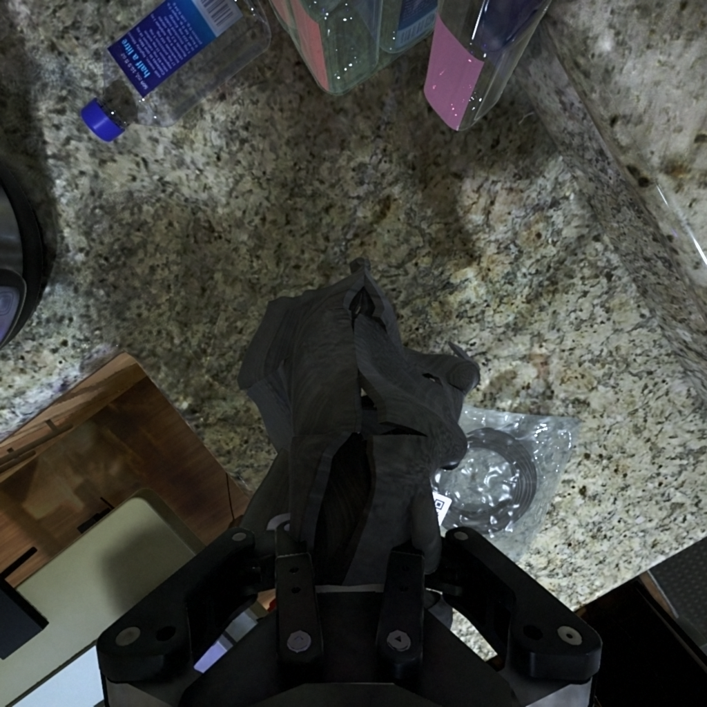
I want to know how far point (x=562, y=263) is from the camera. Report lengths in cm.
42 cm
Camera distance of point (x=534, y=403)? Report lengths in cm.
45 cm
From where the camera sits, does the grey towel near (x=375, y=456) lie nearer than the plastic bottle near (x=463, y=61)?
Yes
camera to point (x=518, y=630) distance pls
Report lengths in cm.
11 cm
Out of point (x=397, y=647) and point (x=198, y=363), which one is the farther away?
Point (x=198, y=363)
